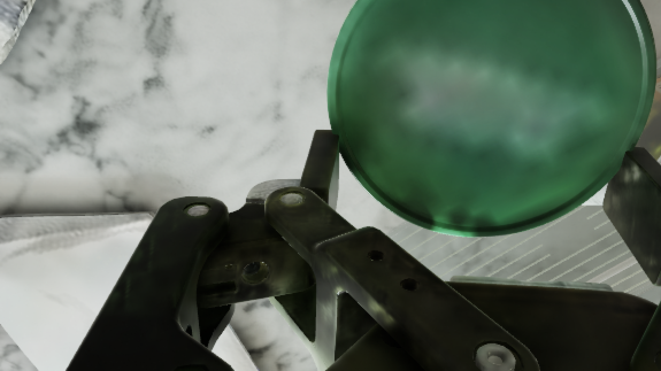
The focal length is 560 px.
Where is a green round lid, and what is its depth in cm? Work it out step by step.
Pixel: (477, 125)
Edges: (326, 97), (654, 97)
Apparent size = 654 - 326 = 328 px
Physical size: about 8.6 cm
Depth = focal length * physical size / apparent size = 560 * 8.6 / 328 = 14.7 cm
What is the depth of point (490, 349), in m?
0.076
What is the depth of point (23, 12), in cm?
28.5
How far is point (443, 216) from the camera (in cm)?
16.7
